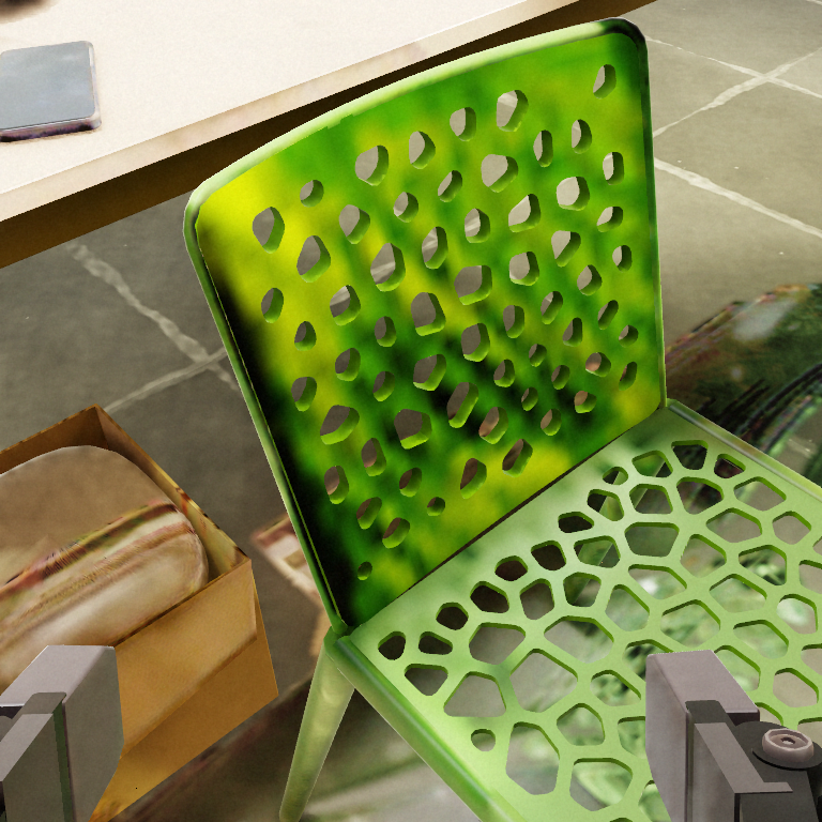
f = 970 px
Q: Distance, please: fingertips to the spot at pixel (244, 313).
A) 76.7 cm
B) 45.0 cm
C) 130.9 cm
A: B
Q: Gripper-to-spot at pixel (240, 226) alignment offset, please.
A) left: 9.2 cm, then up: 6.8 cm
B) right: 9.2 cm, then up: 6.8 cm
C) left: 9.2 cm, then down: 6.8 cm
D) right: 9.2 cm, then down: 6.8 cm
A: A
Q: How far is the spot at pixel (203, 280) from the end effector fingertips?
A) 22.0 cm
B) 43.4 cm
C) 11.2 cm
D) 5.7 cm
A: B
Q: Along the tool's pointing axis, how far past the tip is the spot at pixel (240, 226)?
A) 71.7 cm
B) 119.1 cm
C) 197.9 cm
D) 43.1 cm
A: D
